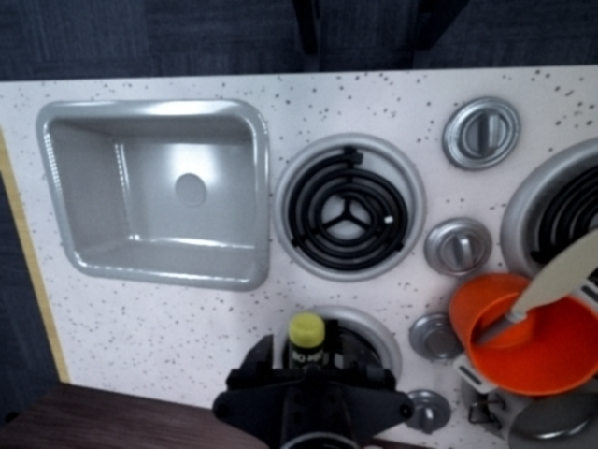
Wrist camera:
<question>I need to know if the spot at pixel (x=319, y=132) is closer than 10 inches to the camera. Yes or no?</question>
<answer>Yes.</answer>
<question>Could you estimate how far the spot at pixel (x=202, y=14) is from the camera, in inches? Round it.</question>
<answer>28 inches, roughly.</answer>
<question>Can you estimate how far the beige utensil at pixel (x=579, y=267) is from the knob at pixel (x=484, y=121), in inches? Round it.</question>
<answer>roughly 4 inches</answer>
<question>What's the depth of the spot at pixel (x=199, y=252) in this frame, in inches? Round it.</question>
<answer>12 inches from the camera.</answer>
